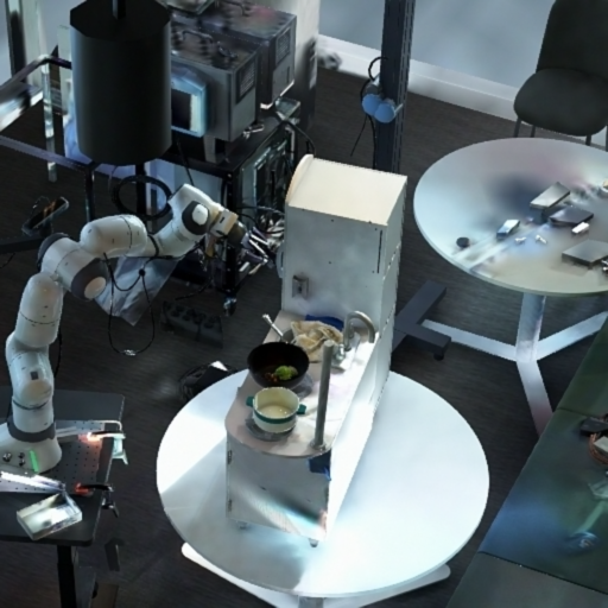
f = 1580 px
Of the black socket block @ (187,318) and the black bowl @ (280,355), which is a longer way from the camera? the black socket block
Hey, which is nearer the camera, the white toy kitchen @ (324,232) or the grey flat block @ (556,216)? the white toy kitchen
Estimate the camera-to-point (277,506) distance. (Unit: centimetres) approx. 442cm
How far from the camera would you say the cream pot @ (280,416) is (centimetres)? approx. 424cm
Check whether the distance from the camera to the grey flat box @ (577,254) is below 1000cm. yes
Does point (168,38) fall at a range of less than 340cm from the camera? yes
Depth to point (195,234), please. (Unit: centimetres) approx. 438cm
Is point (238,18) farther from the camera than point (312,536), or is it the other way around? point (238,18)
